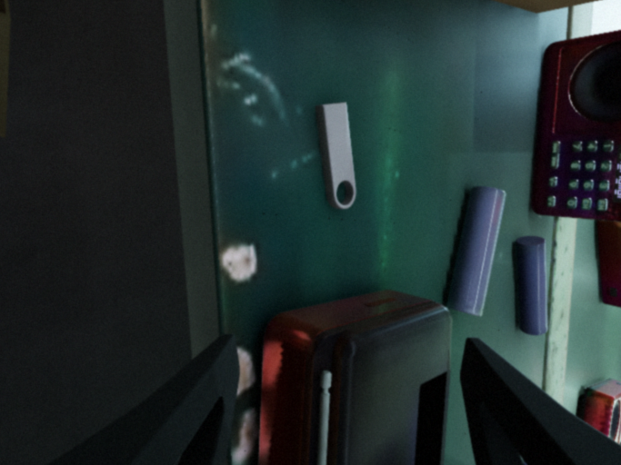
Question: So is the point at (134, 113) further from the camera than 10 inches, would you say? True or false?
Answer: true

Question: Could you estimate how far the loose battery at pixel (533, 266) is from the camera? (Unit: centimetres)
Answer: The depth is 26.8 centimetres.

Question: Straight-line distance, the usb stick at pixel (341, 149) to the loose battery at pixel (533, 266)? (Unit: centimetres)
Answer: approx 18.2 centimetres

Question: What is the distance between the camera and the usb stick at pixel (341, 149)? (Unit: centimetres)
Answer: It's roughly 15.2 centimetres from the lens.

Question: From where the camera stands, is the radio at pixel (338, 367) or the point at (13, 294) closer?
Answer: The radio at pixel (338, 367) is closer to the camera.

